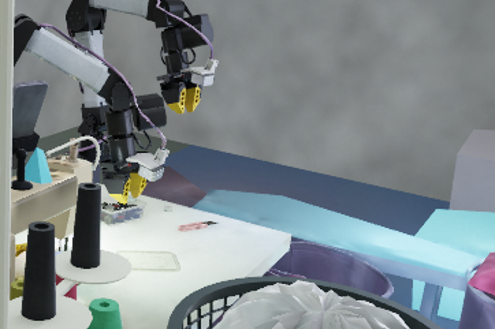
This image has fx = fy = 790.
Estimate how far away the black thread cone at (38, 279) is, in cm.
96.6
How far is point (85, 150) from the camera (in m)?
2.141
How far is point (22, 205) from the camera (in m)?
1.289
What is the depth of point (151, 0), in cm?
189.1
